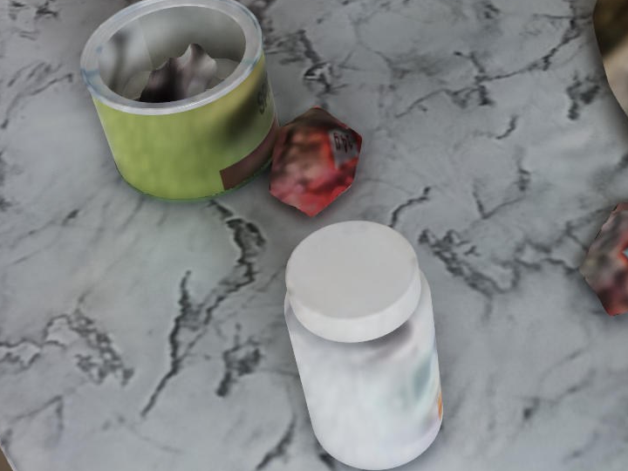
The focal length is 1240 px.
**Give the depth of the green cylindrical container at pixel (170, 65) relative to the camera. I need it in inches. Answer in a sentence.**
Relative to the camera, the green cylindrical container at pixel (170, 65) sits at a depth of 23.3 inches.

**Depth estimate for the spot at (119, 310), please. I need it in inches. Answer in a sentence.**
Measured from the camera, the spot at (119, 310) is 22.1 inches away.

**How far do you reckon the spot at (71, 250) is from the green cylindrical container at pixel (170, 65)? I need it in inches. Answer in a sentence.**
The segment joining the spot at (71, 250) and the green cylindrical container at pixel (170, 65) has a length of 3.9 inches.

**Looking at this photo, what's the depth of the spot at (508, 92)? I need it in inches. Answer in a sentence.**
Along the camera's viewing axis, the spot at (508, 92) is 24.5 inches out.

